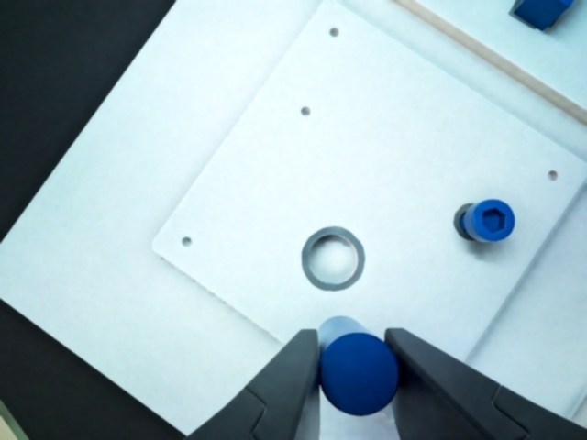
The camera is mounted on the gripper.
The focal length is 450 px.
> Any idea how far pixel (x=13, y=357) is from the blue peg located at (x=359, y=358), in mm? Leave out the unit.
146
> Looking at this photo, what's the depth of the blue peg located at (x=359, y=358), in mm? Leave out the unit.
89
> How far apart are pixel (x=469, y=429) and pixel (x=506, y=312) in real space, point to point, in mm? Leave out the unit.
110
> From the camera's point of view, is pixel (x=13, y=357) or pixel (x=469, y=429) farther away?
pixel (x=13, y=357)
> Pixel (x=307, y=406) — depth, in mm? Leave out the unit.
73
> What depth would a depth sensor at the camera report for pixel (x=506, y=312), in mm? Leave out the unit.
160
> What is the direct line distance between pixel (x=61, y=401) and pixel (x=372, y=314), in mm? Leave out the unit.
120
